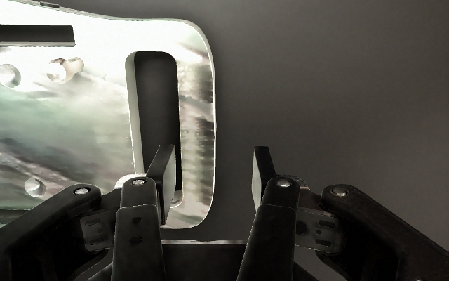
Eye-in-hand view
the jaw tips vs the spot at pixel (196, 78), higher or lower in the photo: lower
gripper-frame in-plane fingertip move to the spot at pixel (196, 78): 0.010 meters to the left, 0.036 meters up
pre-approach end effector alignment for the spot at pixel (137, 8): 0.044 meters to the left, 0.071 meters up
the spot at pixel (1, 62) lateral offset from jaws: 0.114 meters to the left
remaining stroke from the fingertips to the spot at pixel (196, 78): 0.030 meters
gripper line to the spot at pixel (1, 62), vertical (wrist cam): 0.045 meters up
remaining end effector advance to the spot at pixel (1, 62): 0.031 meters
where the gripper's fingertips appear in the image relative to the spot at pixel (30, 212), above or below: above
